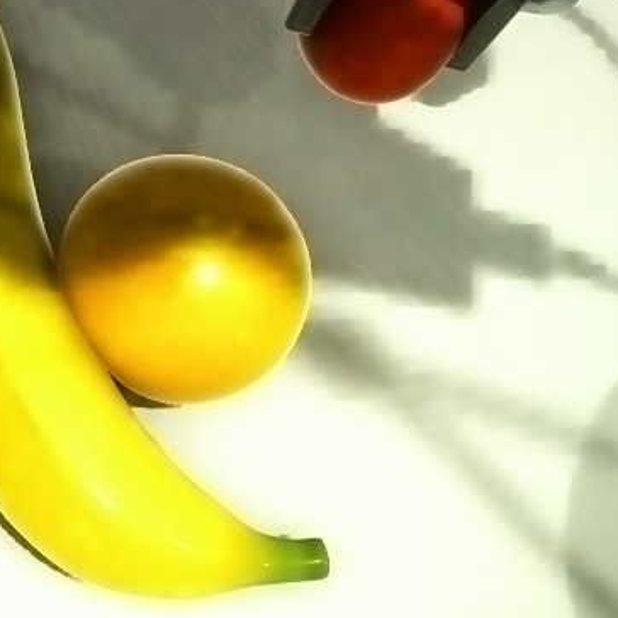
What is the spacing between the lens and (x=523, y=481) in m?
0.32

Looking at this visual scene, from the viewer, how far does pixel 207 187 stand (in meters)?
0.26

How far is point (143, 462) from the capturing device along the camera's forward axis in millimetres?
253

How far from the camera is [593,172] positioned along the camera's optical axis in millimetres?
361

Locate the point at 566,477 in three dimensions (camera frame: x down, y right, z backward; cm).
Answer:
(4.7, 7.1, -32.3)

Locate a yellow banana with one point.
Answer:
(95, 510)

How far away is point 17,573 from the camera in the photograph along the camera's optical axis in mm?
268

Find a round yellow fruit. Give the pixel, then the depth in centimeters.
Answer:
(143, 280), 24.6 centimeters

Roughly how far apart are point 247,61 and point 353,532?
140 millimetres

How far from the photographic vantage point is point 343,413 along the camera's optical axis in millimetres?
309

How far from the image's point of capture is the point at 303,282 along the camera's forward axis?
26.5 centimetres

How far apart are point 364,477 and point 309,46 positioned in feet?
0.37

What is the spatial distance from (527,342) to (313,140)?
0.278 feet

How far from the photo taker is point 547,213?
35.0cm

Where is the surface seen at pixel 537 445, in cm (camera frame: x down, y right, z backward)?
(3.8, 6.3, -32.4)
